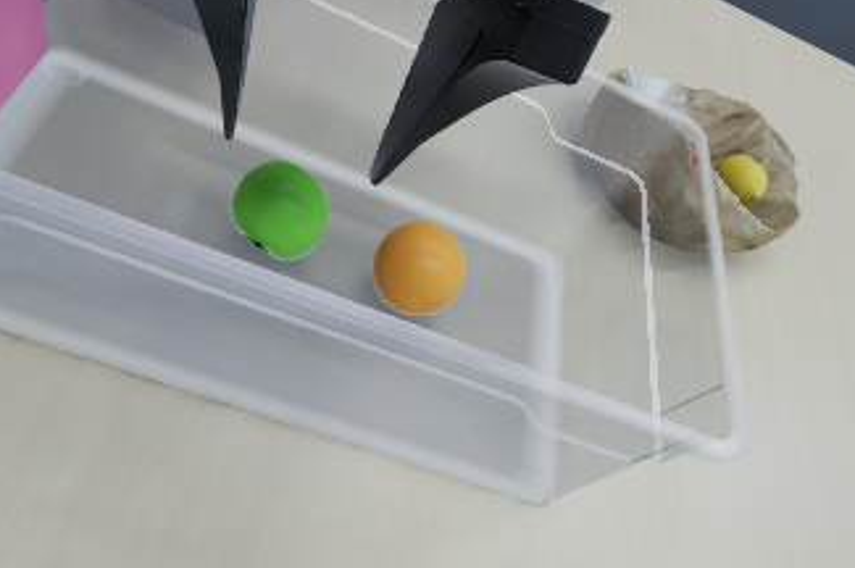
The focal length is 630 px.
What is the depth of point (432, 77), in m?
0.21
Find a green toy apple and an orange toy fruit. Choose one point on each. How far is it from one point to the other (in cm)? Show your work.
Green toy apple: at (272, 203), depth ~ 27.1 cm
Orange toy fruit: at (403, 269), depth ~ 28.6 cm
Difference in the image plane ~ 6.3 cm
Depth difference = 28.6 - 27.1 = 1.5 cm
Distance = sqrt(difference in the image plane**2 + depth difference**2) = sqrt(6.3**2 + 1.5**2) = 6.5 cm
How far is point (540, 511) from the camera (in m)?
0.30
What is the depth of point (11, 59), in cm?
27.6
